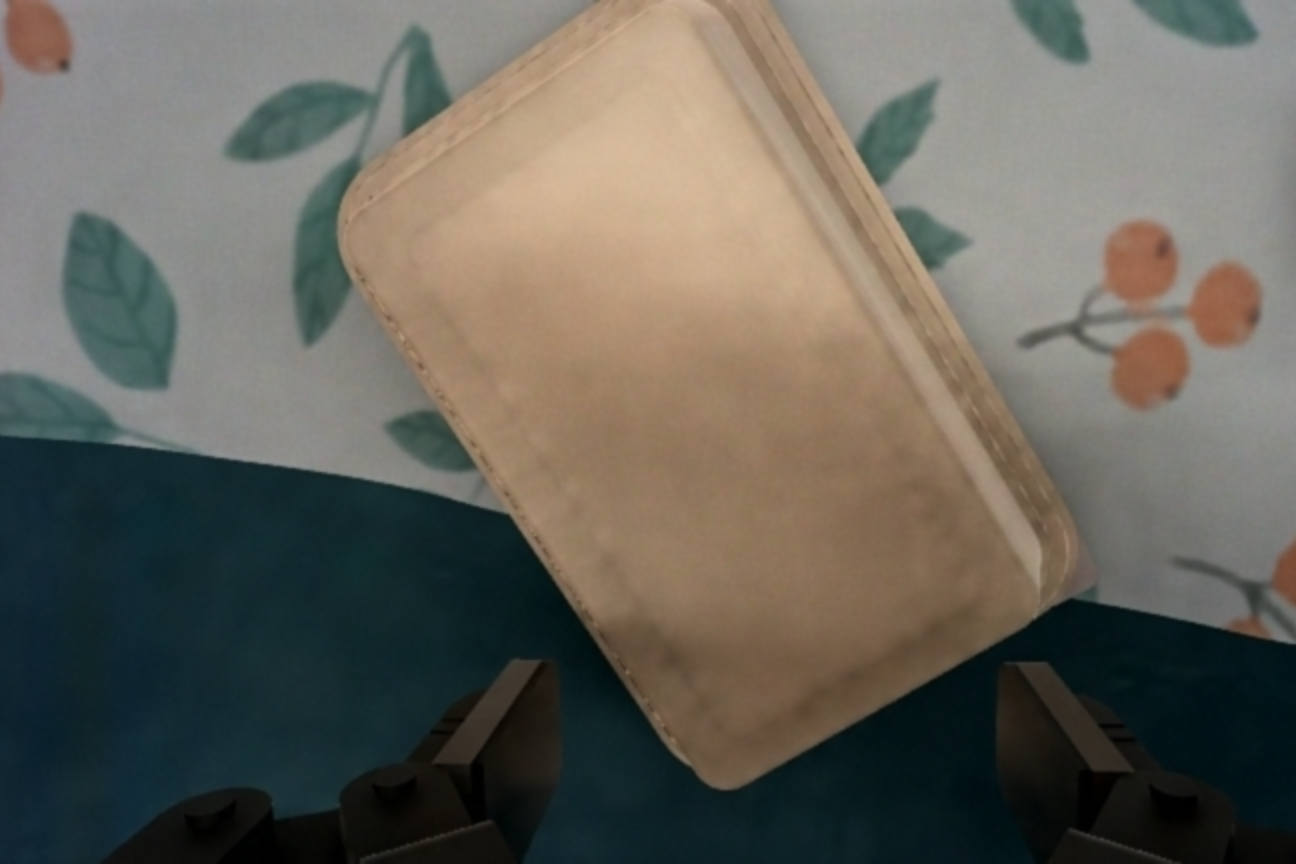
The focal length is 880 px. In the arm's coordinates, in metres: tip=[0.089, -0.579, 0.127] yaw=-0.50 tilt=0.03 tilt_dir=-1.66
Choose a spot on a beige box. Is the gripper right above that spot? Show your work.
Beige box: at (671, 207)
Going straight down, the gripper lands at: (773, 638)
Error right in the picture: about -0.018 m
Error up in the picture: about 0.086 m
Picture right, in the arm's axes = (cos(yaw), sin(yaw)) = (cos(-0.50), sin(-0.50)) = (0.878, -0.479)
Picture up, in the arm's axes = (-sin(yaw), cos(yaw)) = (0.479, 0.878)
Move = error right * picture right + error up * picture up = -0.018 * (0.878, -0.479) + 0.086 * (0.479, 0.878) = (0.025, 0.084) m
Goal = tip + move = (0.089, -0.579) + (0.025, 0.084) = (0.114, -0.495) m
Length of the move = sqrt(0.025^2 + 0.084^2) = 0.088 m
Lined up (within 0.02 m)? 0.088 >= 0.02, so no
